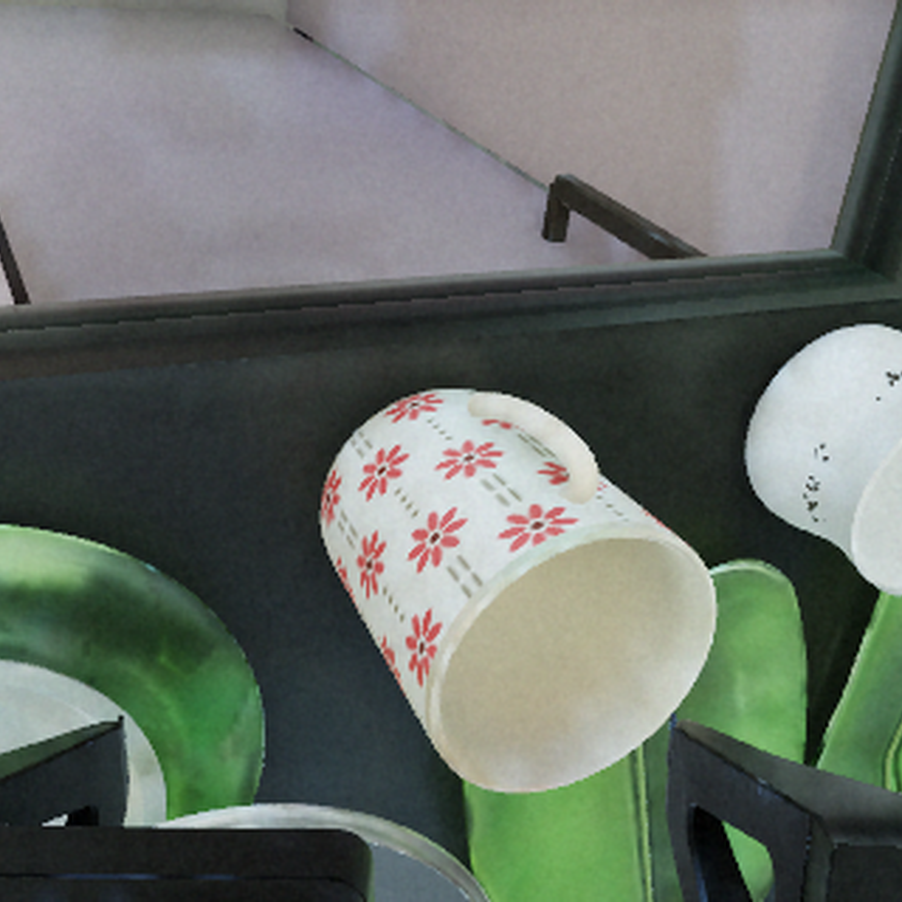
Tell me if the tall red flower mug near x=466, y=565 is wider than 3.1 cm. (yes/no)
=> yes
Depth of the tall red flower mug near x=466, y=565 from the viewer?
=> About 29 cm.
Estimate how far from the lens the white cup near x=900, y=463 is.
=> About 44 cm from the camera.
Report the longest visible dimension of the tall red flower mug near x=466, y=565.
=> 12 cm end to end.
